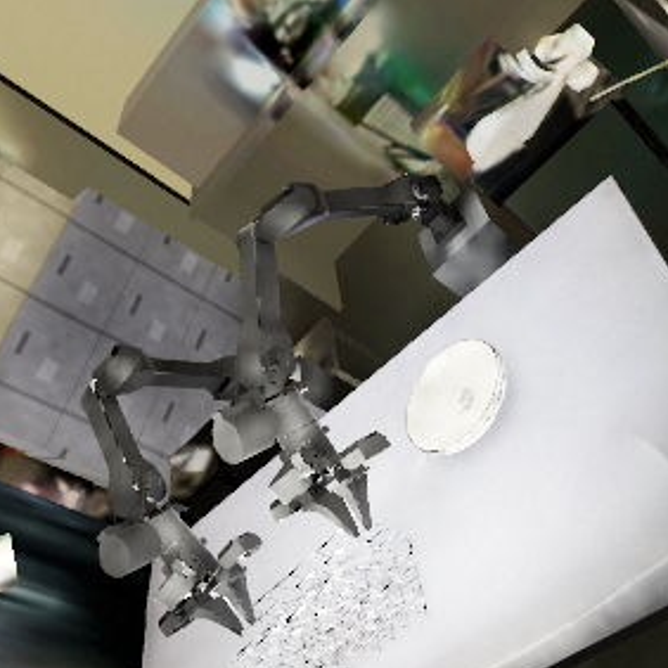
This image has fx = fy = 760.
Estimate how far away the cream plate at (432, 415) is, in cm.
110.6
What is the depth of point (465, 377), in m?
1.11
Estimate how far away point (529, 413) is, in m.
1.00
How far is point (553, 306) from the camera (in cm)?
106.1
